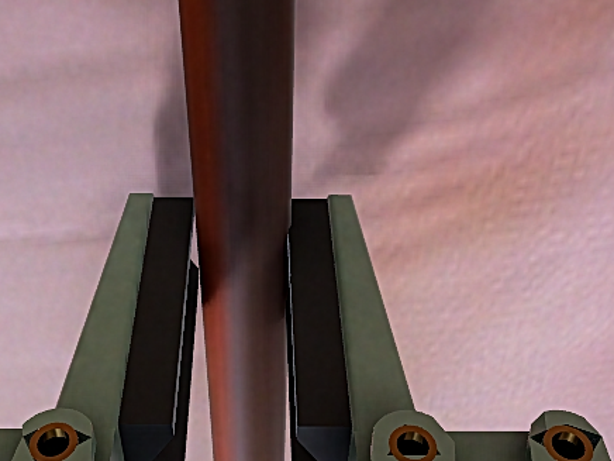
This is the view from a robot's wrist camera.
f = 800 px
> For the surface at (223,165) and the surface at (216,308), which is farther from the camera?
The surface at (216,308)
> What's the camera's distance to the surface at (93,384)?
11.3 centimetres
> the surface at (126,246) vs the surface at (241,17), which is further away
The surface at (126,246)
